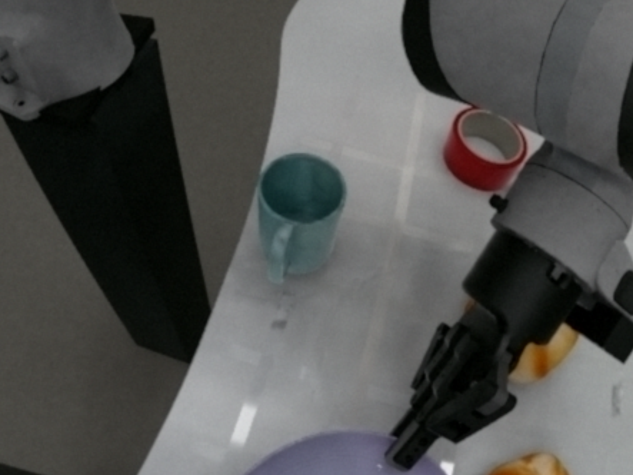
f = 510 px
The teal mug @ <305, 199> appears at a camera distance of 511 mm.
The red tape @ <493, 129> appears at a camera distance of 605 mm.
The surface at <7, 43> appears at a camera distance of 389 mm.
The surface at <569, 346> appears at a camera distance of 451 mm.
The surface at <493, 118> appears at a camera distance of 592 mm.
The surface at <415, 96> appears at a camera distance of 653 mm.
